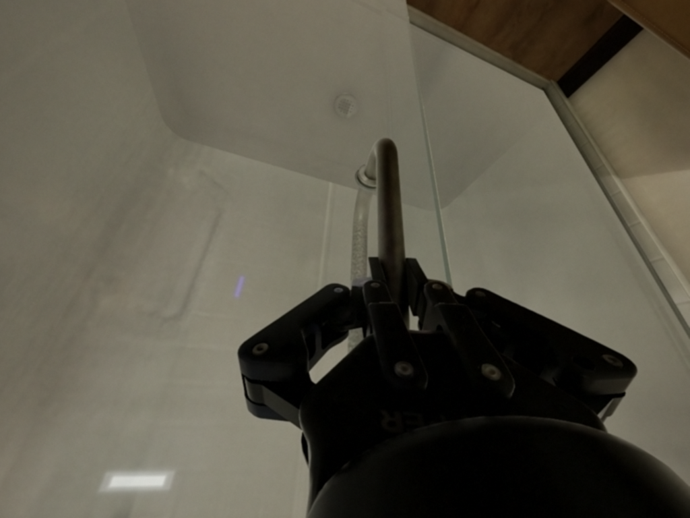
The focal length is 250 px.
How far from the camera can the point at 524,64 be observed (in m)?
0.98

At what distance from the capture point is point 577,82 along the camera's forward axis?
0.95 metres

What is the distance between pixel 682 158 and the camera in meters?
0.65

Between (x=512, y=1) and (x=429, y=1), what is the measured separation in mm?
272

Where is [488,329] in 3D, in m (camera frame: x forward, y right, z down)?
(0.126, 0.072, 0.035)

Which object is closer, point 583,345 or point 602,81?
point 583,345

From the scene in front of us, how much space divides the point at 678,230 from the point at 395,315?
0.99 m

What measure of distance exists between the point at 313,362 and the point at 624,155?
1.15 m

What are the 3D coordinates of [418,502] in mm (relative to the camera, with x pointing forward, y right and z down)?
(34, 10, 32)

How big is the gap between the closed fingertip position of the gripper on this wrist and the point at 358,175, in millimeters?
146

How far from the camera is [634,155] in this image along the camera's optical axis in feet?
2.46

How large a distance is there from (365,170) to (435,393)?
0.24 metres

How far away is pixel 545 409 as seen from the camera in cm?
6.9

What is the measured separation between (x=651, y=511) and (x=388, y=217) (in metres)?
0.16

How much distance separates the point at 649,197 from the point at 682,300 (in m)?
0.30

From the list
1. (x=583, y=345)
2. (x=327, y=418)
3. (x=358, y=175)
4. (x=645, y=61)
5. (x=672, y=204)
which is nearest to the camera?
(x=327, y=418)

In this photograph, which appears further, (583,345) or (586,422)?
(583,345)

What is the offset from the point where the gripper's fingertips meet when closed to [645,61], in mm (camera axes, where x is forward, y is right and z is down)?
(597, 889, -611)

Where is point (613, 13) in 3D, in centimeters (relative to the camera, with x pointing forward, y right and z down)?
(84.4, 90.3, -82.4)

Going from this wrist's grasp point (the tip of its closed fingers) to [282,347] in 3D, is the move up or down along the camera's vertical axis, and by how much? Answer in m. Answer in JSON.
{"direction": "down", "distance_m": 0.022}

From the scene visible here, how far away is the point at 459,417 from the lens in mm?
66

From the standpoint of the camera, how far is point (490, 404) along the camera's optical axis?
6.8cm

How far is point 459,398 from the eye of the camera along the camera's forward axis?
0.07 m

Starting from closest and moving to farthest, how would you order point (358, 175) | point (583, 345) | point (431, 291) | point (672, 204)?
point (583, 345), point (431, 291), point (358, 175), point (672, 204)

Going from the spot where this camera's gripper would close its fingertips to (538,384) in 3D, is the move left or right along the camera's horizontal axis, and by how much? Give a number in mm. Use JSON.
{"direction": "right", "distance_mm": 29}

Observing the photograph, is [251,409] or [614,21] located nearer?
[251,409]

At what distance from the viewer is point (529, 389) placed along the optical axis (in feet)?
0.25
